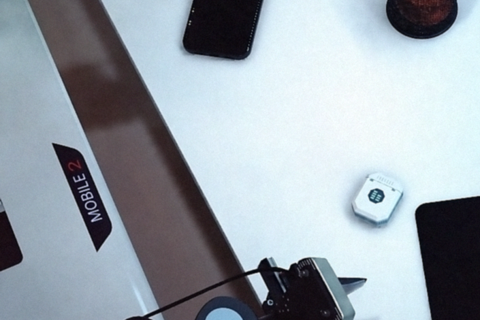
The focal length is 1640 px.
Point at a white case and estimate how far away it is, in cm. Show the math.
Location: (382, 191)
Endpoints: (364, 221), (389, 176)
Apparent span = √((389 - 364)² + (221 - 176)²) = 51 px
Real span ≈ 5.7 cm
Distance = focal length × real span / apparent span = 1640 × 5.7 / 51 = 183.3 cm
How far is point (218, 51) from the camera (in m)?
1.907
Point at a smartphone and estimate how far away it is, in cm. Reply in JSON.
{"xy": [213, 30], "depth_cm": 192.0}
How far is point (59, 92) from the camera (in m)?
1.901
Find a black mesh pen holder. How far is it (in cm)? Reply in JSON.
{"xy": [423, 33], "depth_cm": 190.8}
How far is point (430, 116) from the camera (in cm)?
186.6
